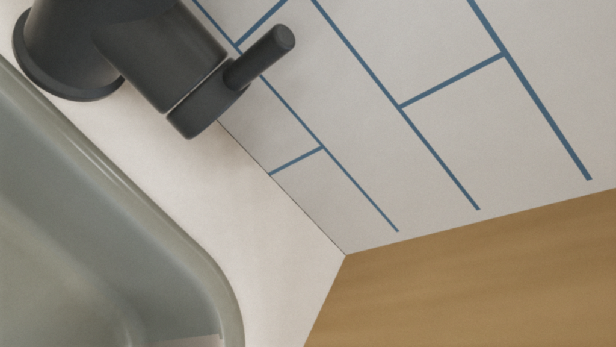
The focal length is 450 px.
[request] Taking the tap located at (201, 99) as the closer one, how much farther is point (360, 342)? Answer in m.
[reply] 0.032 meters
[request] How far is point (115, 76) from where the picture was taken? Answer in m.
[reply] 0.155 meters
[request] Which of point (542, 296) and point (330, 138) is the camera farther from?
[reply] point (330, 138)
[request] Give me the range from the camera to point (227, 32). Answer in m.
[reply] 0.160 meters
